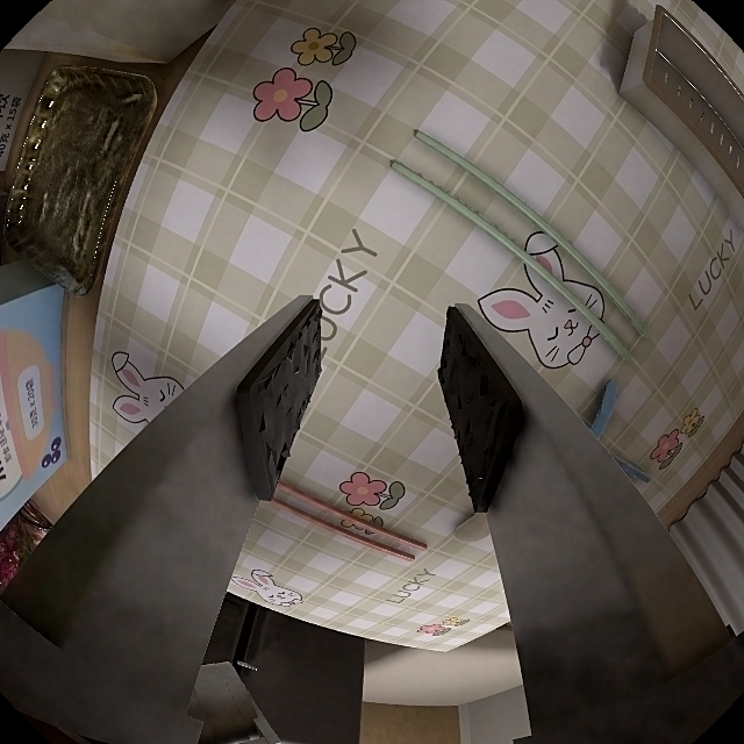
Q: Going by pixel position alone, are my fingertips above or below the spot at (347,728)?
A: above
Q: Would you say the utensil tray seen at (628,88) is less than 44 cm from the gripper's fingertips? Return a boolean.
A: true
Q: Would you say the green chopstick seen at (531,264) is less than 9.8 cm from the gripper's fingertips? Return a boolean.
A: false
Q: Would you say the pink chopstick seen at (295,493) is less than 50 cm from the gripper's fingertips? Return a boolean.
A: true
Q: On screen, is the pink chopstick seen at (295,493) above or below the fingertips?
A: below
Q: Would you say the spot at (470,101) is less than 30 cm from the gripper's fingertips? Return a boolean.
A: true
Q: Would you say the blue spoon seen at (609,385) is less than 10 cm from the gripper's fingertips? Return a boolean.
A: false
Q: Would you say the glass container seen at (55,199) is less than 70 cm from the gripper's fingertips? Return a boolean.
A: true
